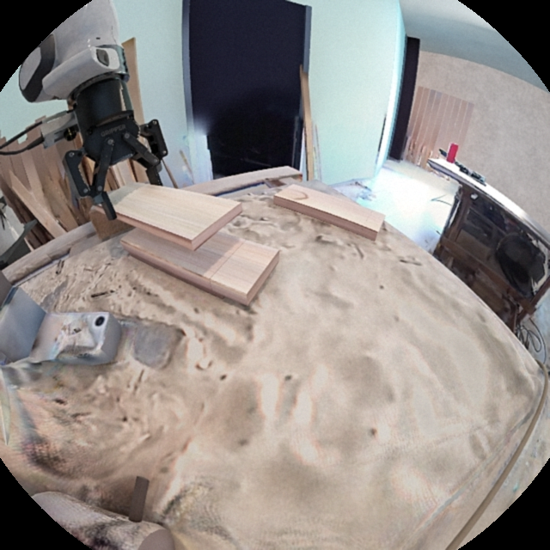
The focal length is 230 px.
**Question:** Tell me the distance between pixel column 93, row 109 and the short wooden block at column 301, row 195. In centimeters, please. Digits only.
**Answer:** 35.7

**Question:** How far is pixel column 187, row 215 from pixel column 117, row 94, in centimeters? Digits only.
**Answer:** 18.2

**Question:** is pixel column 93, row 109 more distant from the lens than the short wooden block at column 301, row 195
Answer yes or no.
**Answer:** no

